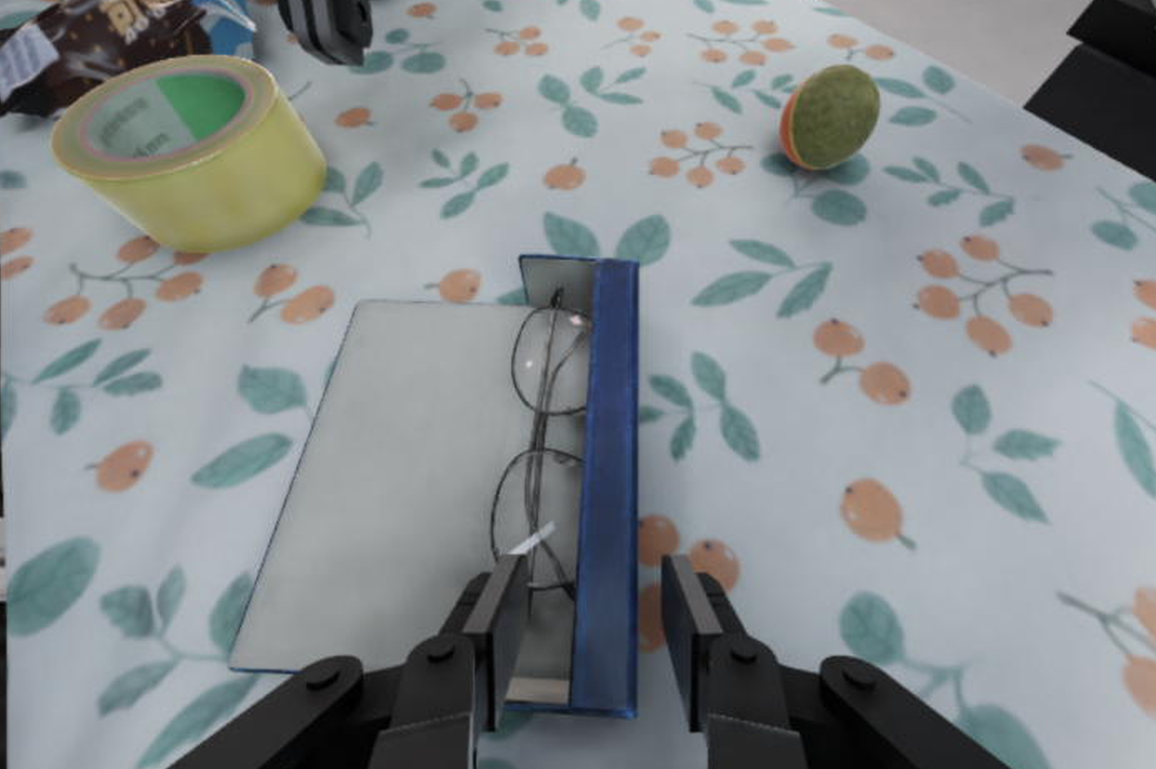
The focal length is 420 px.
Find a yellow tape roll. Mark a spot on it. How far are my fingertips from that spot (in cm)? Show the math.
Where the fingertips would meet: at (594, 596), depth ~ 11.9 cm
Yellow tape roll: at (252, 168), depth ~ 21.3 cm
Ahead = object depth - fingertip depth = 21.3 - 11.9 = 9.4 cm
Right of the fingertips ~ -17.4 cm
Down from the fingertips ~ -16.9 cm
Distance = sqrt(ahead**2 + right**2 + down**2) = sqrt(9.4**2 + (-17.4)**2 + (-16.9)**2) = 26.0 cm
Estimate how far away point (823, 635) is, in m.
0.151
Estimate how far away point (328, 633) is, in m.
0.151
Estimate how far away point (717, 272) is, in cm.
22.6
